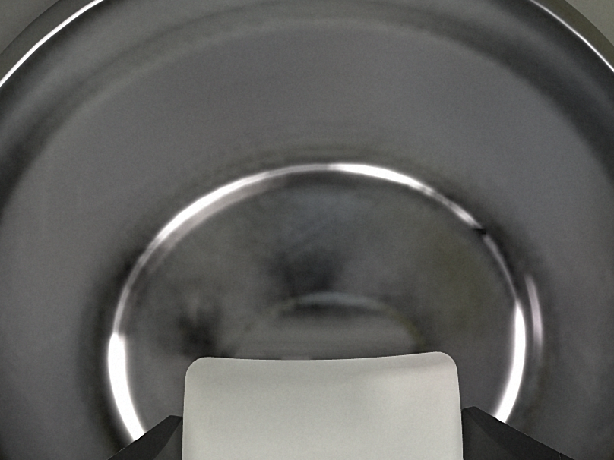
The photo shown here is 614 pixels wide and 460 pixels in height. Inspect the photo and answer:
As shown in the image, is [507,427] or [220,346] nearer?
[507,427]

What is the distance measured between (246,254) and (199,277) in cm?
1.8

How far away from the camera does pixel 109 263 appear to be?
0.321 ft

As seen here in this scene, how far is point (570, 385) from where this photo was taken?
0.298ft

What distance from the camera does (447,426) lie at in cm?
7.5

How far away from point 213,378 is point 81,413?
69 millimetres

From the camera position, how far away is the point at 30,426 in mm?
67

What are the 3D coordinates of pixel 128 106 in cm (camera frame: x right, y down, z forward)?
(-4.0, -2.8, 6.2)

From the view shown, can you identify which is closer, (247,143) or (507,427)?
(507,427)

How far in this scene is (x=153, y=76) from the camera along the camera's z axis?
0.192ft

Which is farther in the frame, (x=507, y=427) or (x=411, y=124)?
(x=411, y=124)

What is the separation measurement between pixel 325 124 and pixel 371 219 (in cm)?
3.6

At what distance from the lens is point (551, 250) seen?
9.4cm

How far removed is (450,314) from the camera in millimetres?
111

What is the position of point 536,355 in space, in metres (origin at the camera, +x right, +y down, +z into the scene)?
(0.097, 0.054, 0.107)

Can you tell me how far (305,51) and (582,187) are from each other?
8.5cm

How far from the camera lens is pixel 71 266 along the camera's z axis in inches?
3.33
